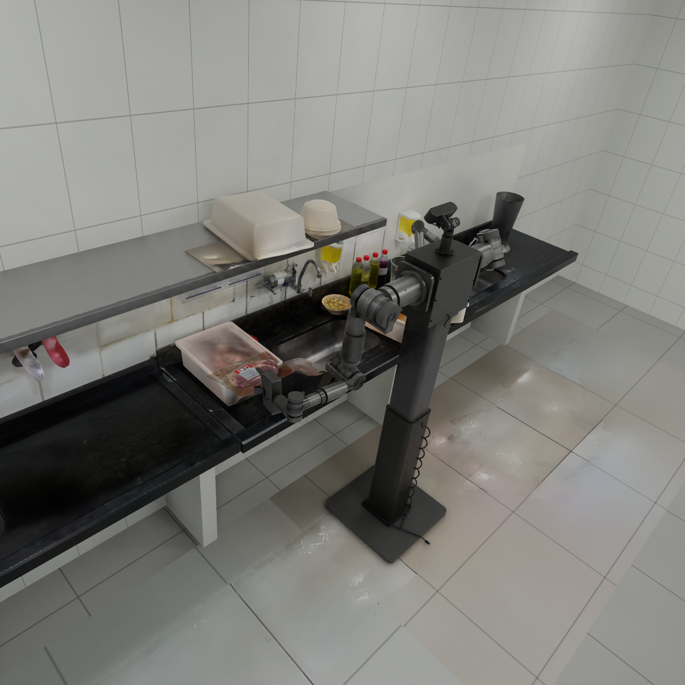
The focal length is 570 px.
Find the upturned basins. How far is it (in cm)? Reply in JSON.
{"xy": [316, 218], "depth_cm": 224.7}
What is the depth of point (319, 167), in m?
2.61
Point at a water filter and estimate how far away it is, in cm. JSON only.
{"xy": [268, 279], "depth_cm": 264.4}
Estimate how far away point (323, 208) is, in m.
2.25
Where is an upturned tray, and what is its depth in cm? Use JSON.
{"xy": [248, 218], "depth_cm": 204.8}
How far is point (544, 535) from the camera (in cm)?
305.2
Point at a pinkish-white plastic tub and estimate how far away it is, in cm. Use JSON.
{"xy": [228, 344], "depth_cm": 247.1}
